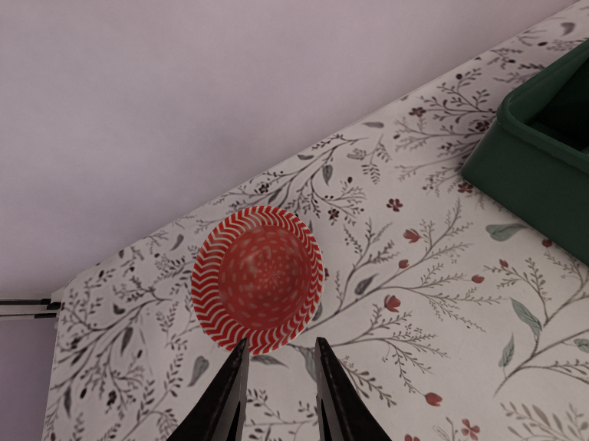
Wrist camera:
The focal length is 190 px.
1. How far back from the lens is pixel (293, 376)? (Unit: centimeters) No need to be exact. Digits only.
19
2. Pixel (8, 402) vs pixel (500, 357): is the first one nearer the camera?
no
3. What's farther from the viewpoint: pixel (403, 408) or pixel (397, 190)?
pixel (397, 190)
